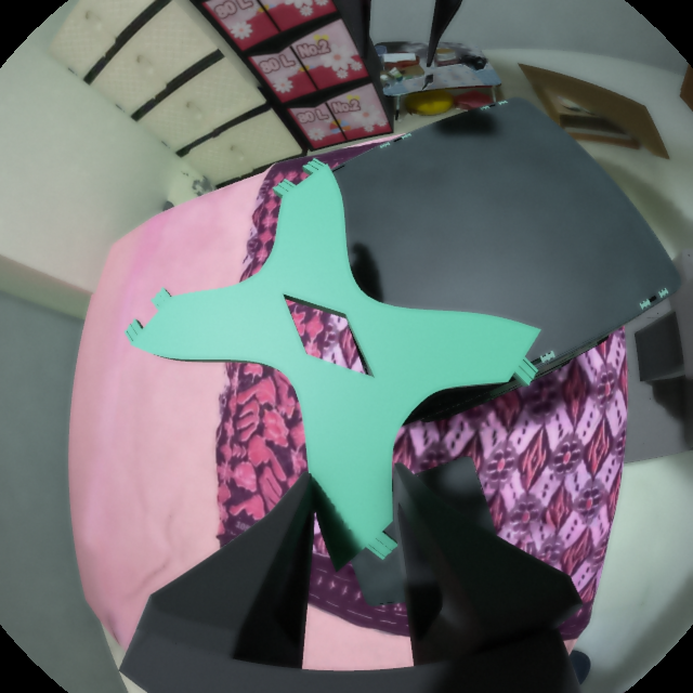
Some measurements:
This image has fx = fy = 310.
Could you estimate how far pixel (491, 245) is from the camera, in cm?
16.4 cm
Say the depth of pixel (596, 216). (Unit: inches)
5.5 in
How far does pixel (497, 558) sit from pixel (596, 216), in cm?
20.6 cm
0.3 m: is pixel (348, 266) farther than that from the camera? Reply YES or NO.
NO
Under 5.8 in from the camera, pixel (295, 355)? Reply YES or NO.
YES
